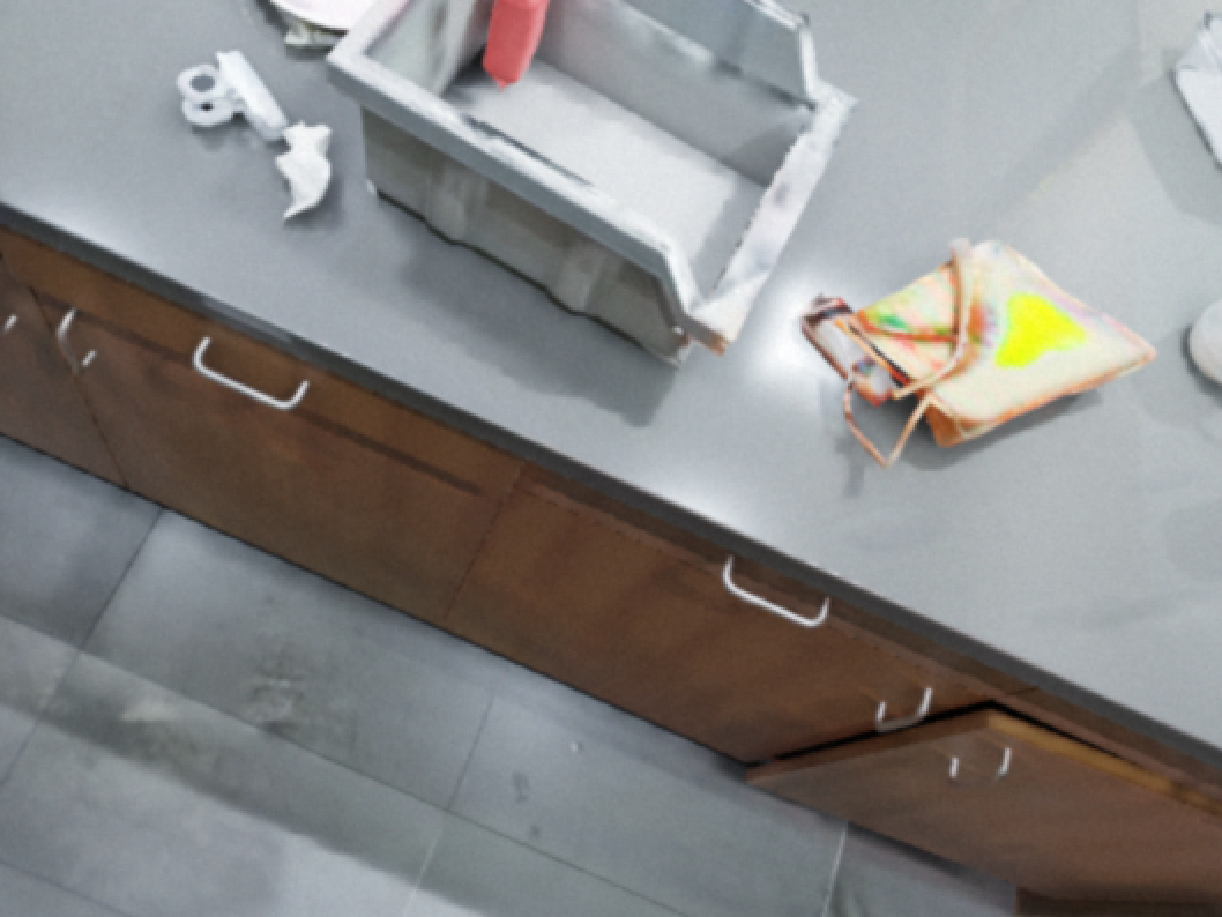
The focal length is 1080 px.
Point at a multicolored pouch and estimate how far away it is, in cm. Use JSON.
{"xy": [1031, 336], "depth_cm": 92.1}
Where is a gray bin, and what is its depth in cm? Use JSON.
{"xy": [724, 109], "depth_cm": 96.6}
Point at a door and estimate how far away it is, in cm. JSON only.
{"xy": [1003, 818], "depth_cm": 132.0}
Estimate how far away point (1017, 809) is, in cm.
126.2
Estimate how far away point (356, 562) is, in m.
1.489
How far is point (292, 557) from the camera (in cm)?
160.3
